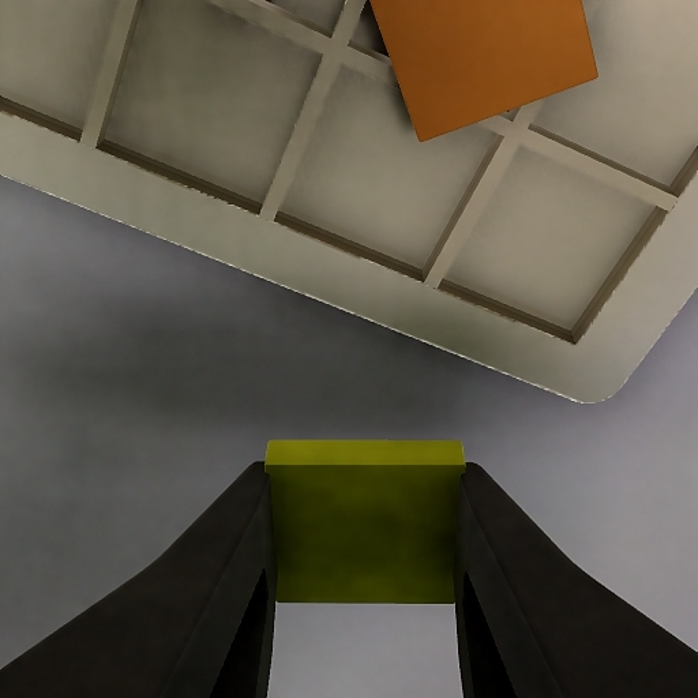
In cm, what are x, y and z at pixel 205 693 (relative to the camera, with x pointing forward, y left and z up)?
(7.2, 1.3, -3.0)

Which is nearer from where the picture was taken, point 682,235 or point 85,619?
point 85,619

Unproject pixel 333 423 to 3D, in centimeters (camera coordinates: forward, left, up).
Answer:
(16.0, 0.3, -1.4)

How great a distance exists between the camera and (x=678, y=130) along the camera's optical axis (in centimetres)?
12.6

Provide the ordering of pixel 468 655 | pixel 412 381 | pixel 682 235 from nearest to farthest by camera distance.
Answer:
pixel 468 655 < pixel 682 235 < pixel 412 381

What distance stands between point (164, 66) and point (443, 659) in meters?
0.14

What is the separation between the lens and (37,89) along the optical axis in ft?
0.41

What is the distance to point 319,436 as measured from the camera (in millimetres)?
162

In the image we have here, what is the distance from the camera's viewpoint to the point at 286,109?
0.13m

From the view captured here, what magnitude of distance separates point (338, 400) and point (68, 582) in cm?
8.0

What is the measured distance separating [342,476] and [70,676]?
0.05m

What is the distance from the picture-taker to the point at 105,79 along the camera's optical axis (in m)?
0.12

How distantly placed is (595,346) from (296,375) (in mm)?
54

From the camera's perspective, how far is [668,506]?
0.17m

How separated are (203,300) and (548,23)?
73 millimetres

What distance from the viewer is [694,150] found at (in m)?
0.13

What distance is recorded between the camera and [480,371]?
153mm

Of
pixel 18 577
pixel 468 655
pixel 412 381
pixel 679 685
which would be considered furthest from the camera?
pixel 18 577

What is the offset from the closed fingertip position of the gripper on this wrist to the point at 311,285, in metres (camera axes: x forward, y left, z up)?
(0.020, 0.008, 0.031)

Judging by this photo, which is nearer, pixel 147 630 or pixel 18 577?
pixel 147 630

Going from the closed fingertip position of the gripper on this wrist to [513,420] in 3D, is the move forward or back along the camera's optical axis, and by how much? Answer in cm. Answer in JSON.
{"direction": "forward", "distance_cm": 4.2}

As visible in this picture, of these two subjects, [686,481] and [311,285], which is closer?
[311,285]

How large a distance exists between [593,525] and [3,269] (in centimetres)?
12.5

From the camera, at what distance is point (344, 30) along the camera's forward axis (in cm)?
11.5

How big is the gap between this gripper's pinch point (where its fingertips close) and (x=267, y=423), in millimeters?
48

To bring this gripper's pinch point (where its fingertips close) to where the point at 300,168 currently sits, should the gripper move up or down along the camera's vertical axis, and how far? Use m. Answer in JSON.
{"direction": "up", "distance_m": 0.049}

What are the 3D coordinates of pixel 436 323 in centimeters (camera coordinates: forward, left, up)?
(14.0, -1.5, 0.4)
